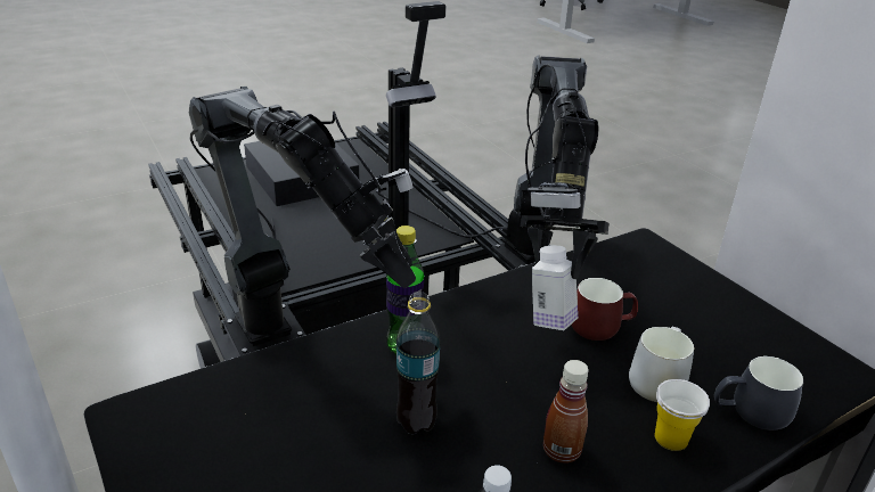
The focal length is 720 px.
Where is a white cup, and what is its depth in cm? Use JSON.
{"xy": [672, 362], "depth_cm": 112.6}
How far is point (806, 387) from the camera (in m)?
1.212
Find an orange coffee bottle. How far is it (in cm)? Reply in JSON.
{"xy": [567, 403], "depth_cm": 100.1}
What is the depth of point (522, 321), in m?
1.340
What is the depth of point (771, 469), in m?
1.109
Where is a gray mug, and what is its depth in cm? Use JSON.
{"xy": [776, 403], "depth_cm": 108.6}
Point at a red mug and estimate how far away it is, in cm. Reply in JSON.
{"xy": [603, 294], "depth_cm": 133.3}
